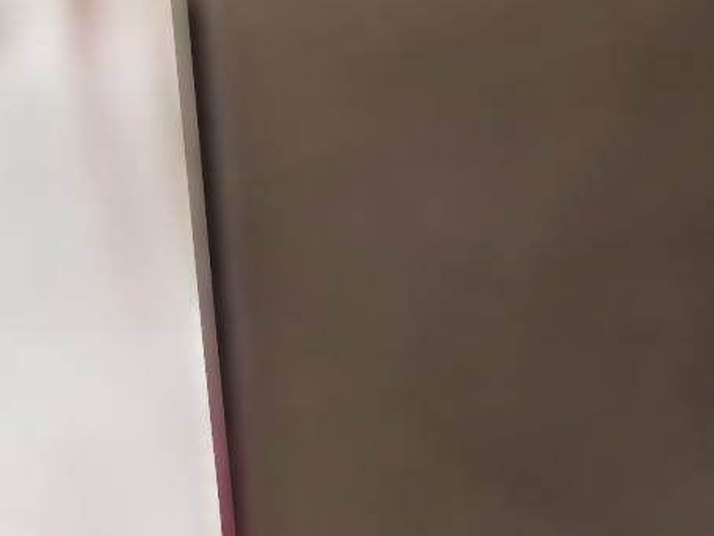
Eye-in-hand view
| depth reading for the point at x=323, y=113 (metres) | 0.18 |
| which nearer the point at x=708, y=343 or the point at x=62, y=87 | point at x=708, y=343 |
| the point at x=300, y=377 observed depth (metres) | 0.20 |
